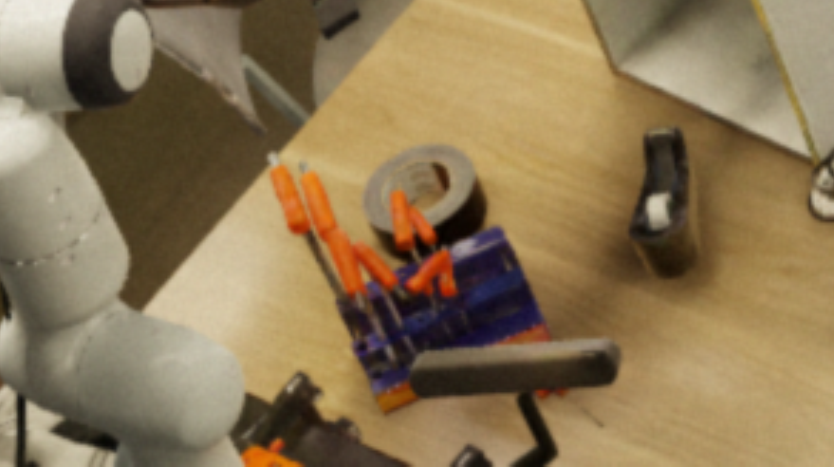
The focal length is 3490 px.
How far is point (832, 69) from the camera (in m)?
3.57
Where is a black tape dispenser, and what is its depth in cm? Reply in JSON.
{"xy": [661, 246], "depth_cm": 354.3}
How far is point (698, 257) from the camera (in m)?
3.59
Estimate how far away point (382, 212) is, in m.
3.74
